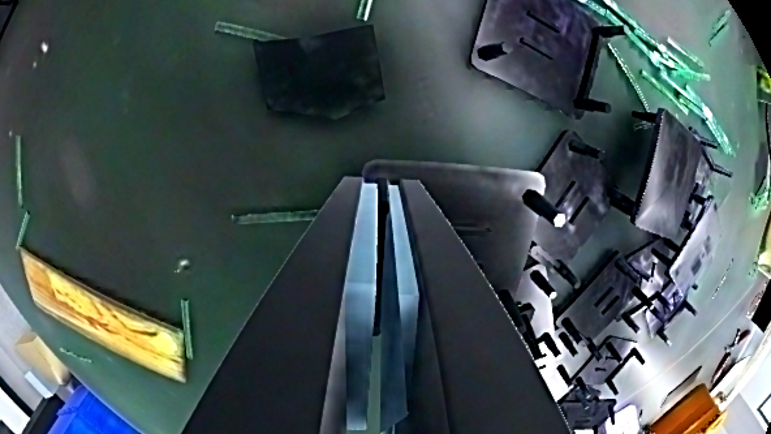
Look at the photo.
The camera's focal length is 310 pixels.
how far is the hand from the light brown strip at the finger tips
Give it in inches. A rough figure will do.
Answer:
About 6 inches.
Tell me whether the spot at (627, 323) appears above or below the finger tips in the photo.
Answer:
Below.
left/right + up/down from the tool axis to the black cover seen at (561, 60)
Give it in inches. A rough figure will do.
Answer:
Right 2 inches, then up 2 inches.
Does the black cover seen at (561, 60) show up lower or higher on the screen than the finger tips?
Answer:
Higher.
